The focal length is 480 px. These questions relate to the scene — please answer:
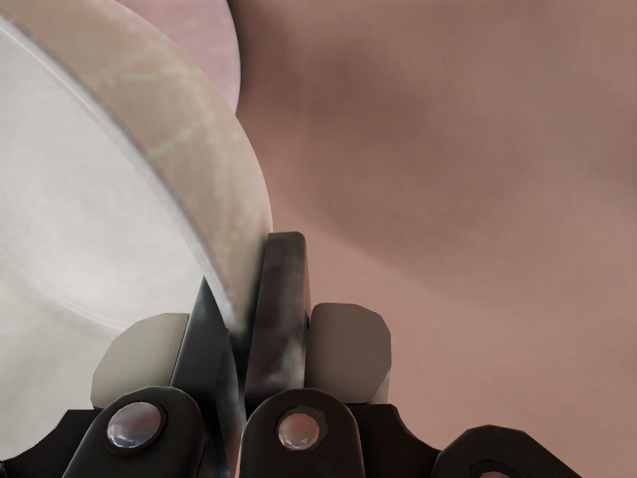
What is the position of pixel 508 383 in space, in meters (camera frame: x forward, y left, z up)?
(0.228, -0.090, -0.069)

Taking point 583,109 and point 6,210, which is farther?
point 583,109

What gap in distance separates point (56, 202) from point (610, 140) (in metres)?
0.17

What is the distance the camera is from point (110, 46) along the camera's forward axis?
6.3 centimetres

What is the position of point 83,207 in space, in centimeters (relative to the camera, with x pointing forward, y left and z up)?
(12.1, 5.9, 0.8)

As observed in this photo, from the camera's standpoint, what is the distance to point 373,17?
0.16m

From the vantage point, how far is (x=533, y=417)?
0.23 meters

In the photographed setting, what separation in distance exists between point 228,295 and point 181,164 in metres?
0.02

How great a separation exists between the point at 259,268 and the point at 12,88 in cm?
7.7

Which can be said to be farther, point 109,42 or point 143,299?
point 143,299

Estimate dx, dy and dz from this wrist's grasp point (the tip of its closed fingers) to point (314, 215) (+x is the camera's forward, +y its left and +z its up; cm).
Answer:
(11.8, -1.0, 1.6)

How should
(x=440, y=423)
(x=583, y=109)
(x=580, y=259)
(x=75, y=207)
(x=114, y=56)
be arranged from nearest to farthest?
(x=114, y=56) → (x=75, y=207) → (x=583, y=109) → (x=580, y=259) → (x=440, y=423)

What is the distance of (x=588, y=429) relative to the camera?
229 millimetres

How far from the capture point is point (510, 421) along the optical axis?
0.24 metres

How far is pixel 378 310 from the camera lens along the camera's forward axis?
22.7 centimetres

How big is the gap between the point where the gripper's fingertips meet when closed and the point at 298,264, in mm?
16

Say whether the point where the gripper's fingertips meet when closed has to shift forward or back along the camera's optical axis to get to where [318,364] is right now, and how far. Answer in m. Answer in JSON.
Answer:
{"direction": "back", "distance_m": 0.026}

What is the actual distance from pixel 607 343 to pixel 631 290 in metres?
0.03

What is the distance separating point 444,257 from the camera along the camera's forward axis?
0.20m

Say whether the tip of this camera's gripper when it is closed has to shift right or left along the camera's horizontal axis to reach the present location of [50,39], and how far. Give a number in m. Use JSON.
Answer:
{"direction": "left", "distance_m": 0.018}

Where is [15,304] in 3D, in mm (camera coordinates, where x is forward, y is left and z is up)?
(140, 88, -19)

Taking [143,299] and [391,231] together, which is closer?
[143,299]

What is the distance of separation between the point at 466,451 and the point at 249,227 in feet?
0.15

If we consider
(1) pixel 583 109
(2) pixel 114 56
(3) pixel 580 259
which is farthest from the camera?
(3) pixel 580 259

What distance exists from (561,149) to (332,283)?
111 millimetres

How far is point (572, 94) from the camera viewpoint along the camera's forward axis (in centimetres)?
15.7

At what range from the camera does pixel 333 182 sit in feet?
0.65
